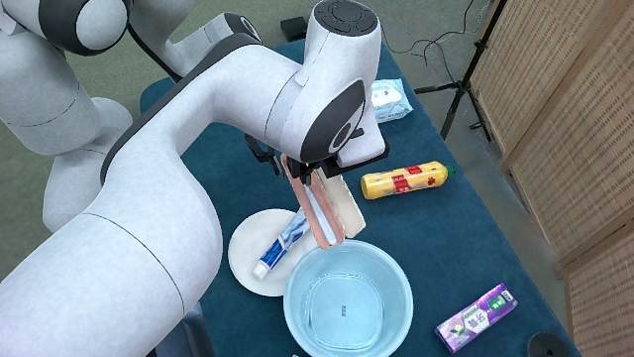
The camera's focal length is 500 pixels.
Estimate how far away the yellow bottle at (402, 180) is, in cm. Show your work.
Physical size ≈ 21.0 cm
Endpoints: (361, 188), (447, 172)
Size in the image = √((447 - 361)² + (188 - 172)²) = 87 px
Distance from the camera = focal length · physical size / size in the image = 500 · 21.0 / 87 = 120.7 cm
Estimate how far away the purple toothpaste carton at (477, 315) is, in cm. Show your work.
Physical size ≈ 18.5 cm
Endpoints: (442, 342), (509, 292)
Size in the image = √((509 - 442)² + (342 - 292)²) = 84 px
Distance from the camera = focal length · physical size / size in the image = 500 · 18.5 / 84 = 110.1 cm
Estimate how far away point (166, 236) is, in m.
0.347
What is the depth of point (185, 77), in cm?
50.7
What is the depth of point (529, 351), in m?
1.029
